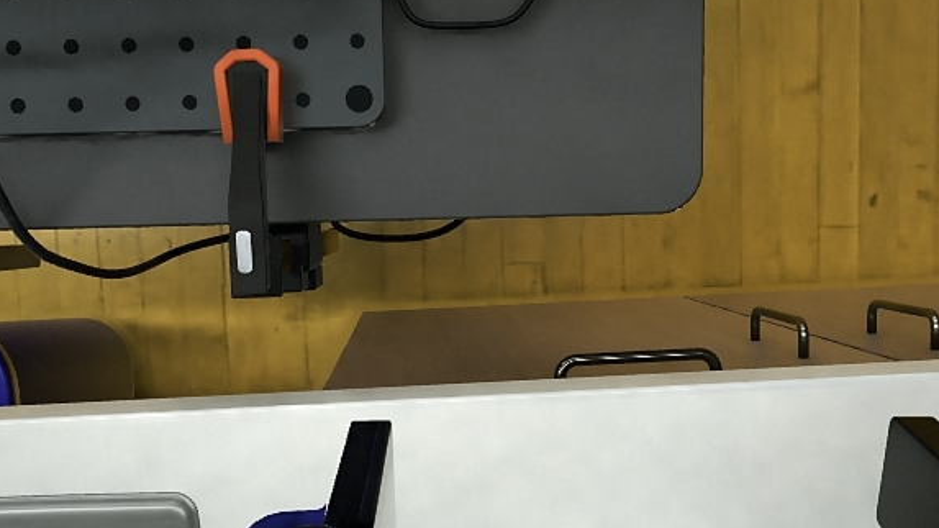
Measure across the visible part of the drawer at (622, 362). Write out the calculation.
True size: about 10.4 cm
Endpoints: (557, 366), (719, 358)
Size in pixels = sqrt((719 - 557)^2 + (366 - 358)^2) = 162 px
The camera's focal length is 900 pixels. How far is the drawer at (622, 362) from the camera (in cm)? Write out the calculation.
Distance from the camera = focal length * true size / size in pixels = 900 * 10.4 / 162 = 57.8 cm
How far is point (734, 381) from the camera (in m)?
0.469
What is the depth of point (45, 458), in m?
0.458
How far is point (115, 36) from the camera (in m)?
0.402
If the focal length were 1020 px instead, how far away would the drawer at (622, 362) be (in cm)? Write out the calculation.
Distance from the camera = focal length * true size / size in pixels = 1020 * 10.4 / 162 = 65.5 cm
